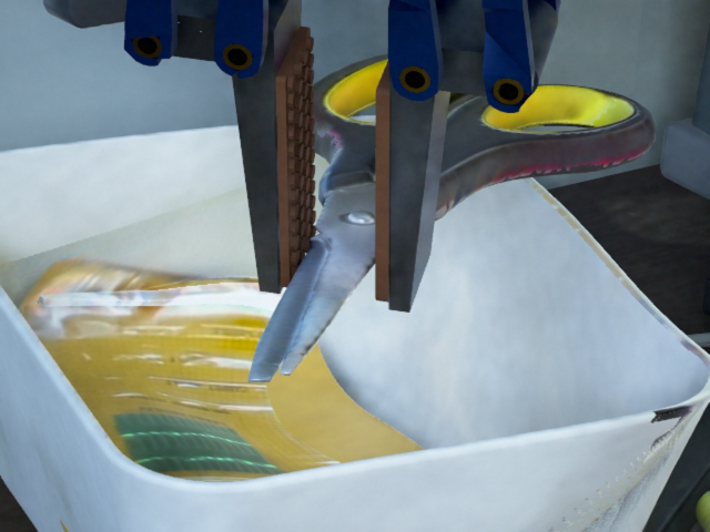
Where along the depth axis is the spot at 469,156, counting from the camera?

Around 64.2 cm

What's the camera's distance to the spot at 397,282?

Around 58.4 cm

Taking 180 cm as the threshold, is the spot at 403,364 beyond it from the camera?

No

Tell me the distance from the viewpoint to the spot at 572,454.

Around 63.4 cm

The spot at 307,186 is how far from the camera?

Around 59.1 cm

